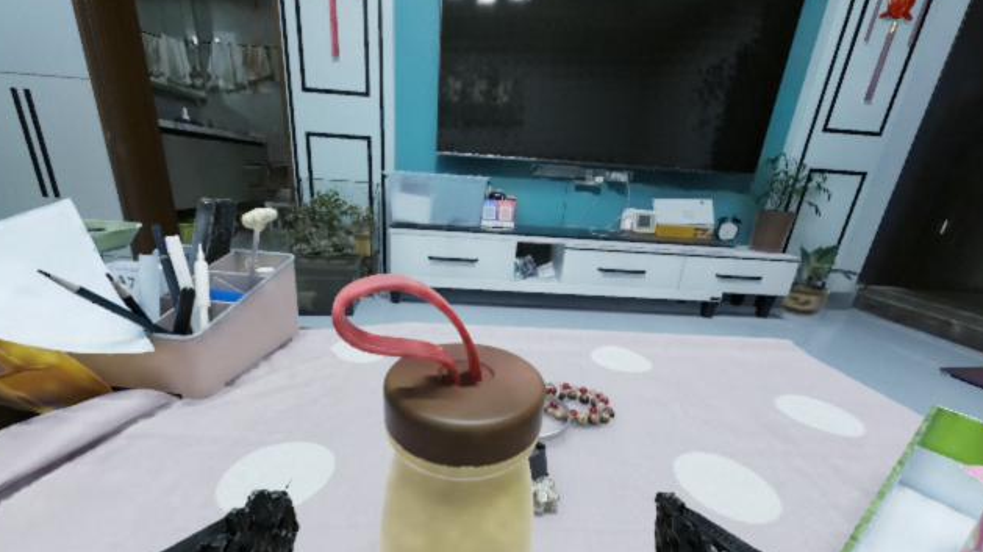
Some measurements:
how should the end effector move to reach the yellow drinking bottle seen at 425,551, relative to itself

1.8cm left, 5.0cm down and 3.3cm forward.

The dark pencil seen at 141,322: nearer than 20cm to the end effector's fingertips?

no

Next target point 935,529: what gripper-frame move gets the fingertips there?

31.2cm right, 14.6cm down and 13.6cm forward.

fingertips to point 138,446, forward component along the approach axis only?

It's 17.3cm.

How far do I shift left or right to line up with point 138,446?

Roughly 26.0cm left for point 138,446.

